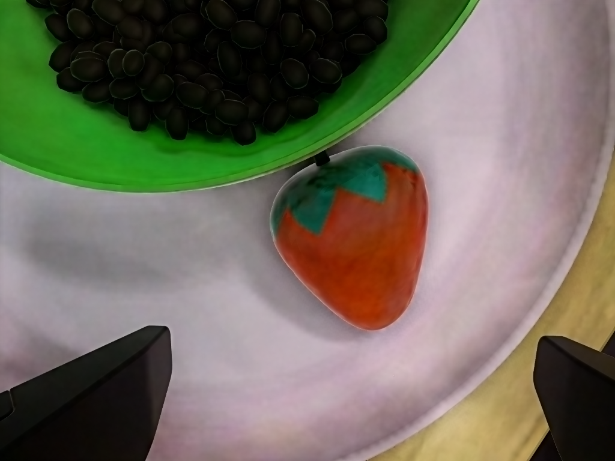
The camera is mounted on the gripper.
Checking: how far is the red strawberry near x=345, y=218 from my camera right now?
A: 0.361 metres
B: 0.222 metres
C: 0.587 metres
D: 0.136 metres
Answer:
D: 0.136 metres
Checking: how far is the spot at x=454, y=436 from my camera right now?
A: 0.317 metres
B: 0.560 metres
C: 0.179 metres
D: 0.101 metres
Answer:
C: 0.179 metres
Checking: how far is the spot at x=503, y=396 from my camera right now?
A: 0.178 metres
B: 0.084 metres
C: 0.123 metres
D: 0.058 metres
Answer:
A: 0.178 metres
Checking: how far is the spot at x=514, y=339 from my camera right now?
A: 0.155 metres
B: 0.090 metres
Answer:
A: 0.155 metres
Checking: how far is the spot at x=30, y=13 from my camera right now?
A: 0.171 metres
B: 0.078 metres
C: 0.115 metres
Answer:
A: 0.171 metres
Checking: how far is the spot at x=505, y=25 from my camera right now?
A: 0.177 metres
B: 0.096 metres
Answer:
A: 0.177 metres
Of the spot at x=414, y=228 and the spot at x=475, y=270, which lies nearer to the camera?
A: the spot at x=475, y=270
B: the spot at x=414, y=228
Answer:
B: the spot at x=414, y=228
